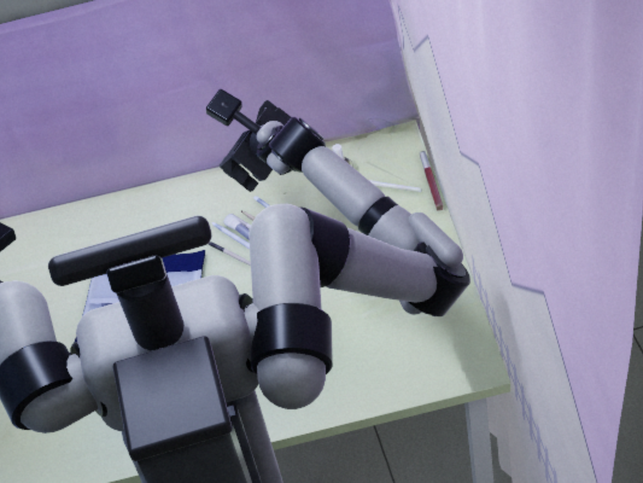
Prompt: Camera distance of the point at column 237, row 412, in m? Digits only.
Response: 1.56

Prompt: Would you say the point at column 12, row 333 sits under 2 m away from the camera?
Response: Yes.

Prompt: Could you work out the distance between the point at column 12, row 333 and the point at column 114, row 278, in m? Digits only.
Response: 0.21

Prompt: The point at column 247, row 405 — depth, in m? Digits only.
Response: 1.58

Prompt: distance camera the point at column 272, row 244
[m] Digits only.
Response: 1.56

Prompt: Tell me if the point at column 292, row 220 is beyond 1 m from the camera.
Response: Yes.

